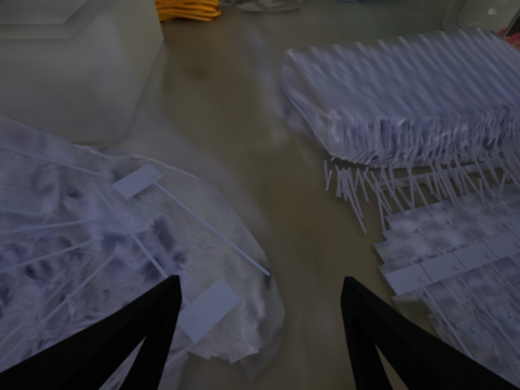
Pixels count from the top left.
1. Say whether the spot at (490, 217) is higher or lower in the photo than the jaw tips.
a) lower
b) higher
b) higher
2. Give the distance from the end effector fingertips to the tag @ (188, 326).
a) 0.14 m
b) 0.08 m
b) 0.08 m
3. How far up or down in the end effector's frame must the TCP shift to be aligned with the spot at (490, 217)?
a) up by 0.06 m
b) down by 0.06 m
b) down by 0.06 m
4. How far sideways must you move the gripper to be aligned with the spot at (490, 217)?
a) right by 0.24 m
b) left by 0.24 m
a) right by 0.24 m
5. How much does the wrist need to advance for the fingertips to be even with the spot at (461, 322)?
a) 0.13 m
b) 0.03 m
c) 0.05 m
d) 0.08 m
d) 0.08 m
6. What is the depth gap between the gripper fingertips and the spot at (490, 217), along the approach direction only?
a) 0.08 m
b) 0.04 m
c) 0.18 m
c) 0.18 m
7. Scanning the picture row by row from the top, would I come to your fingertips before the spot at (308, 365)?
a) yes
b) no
a) yes
